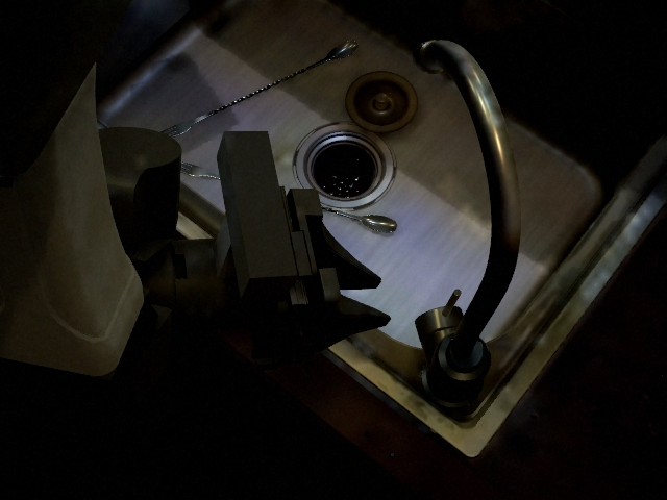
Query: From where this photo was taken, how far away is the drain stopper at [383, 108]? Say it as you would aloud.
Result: Forty inches.
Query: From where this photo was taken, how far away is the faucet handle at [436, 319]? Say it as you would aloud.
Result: Twenty-seven inches.
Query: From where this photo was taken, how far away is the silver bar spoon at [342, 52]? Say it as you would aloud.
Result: Forty-one inches.
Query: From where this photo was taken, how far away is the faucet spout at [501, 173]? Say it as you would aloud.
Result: Nineteen inches.
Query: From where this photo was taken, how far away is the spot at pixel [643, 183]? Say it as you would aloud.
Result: Thirty-one inches.
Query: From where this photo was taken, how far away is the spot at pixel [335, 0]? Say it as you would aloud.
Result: Forty-two inches.
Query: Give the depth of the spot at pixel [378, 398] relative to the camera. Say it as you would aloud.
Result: Twenty-seven inches.
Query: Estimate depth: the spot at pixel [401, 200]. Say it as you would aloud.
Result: Thirty-eight inches.
